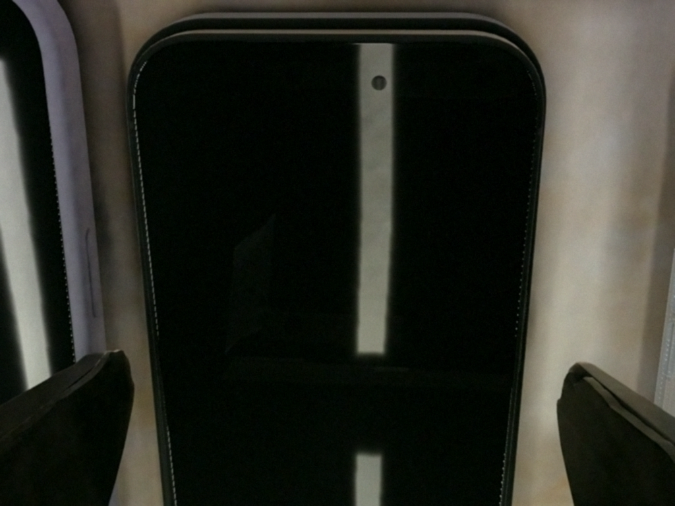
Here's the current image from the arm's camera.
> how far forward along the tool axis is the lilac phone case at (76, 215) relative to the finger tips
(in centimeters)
The lilac phone case at (76, 215): 2.0 cm.
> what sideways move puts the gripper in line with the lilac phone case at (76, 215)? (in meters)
Looks like 0.049 m left.
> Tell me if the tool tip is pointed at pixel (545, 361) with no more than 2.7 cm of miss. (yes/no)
no
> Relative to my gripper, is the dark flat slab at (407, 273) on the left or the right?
Right!
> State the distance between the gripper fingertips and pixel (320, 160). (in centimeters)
Distance is 3.4 cm.
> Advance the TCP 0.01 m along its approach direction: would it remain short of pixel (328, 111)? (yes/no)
yes
